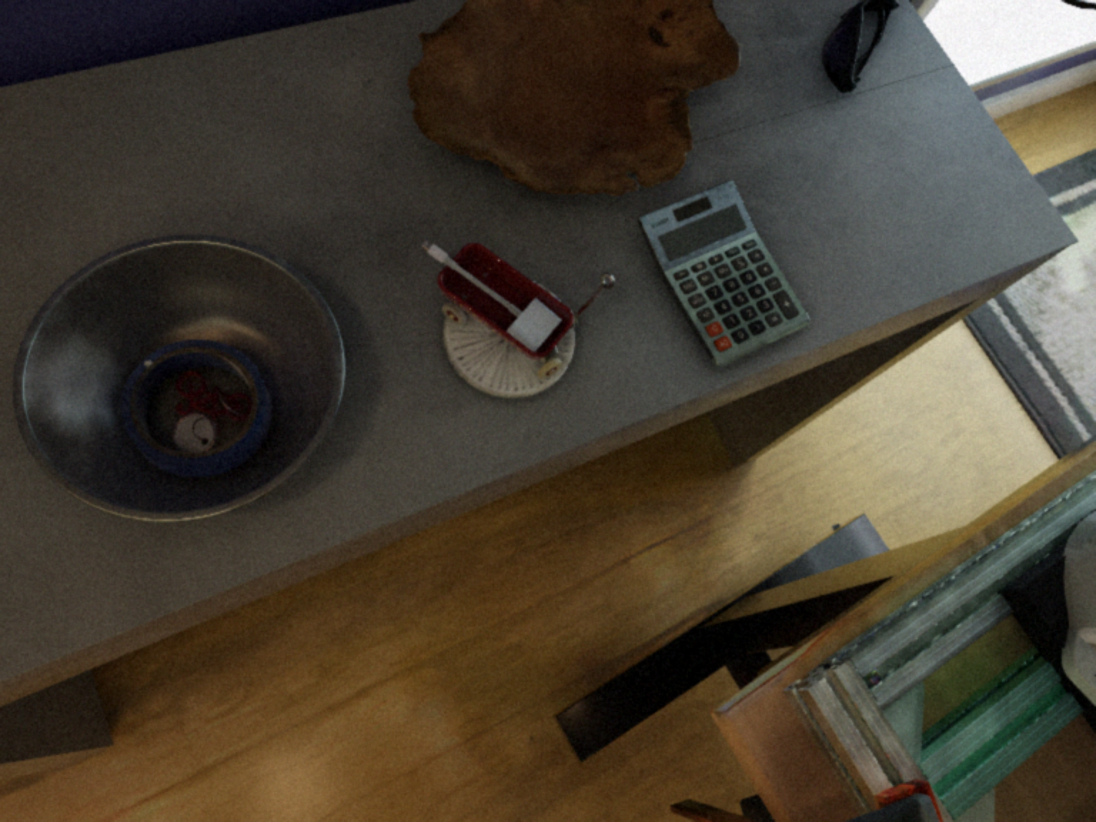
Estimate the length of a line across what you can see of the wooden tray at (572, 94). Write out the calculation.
True span ~ 23.8 cm
Edges: (409, 97), (687, 97)
Span in the image = 687 - 409 = 278 px
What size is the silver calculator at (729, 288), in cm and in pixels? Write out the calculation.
True span ~ 14.2 cm
Edges: (679, 199), (762, 346)
Span in the image = sqrt((762 - 679)**2 + (346 - 199)**2) = 169 px
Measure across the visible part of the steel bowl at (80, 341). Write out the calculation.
True span ~ 19.7 cm
Edges: (13, 378), (344, 378)
Span in the image = 344 - 13 = 331 px
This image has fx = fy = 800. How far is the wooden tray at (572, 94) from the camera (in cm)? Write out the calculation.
Depth = focal length * true span / span in the image = 800 * 23.8 / 278 = 68.5 cm
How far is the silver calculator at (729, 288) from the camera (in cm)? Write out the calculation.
Depth = focal length * true span / span in the image = 800 * 14.2 / 169 = 67.2 cm
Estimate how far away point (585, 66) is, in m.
0.730
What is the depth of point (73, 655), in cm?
51.7
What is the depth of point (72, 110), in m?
0.637
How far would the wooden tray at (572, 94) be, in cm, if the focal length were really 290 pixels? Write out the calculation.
Depth = focal length * true span / span in the image = 290 * 23.8 / 278 = 24.8 cm
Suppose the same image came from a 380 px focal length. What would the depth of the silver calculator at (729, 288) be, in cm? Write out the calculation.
Depth = focal length * true span / span in the image = 380 * 14.2 / 169 = 31.9 cm
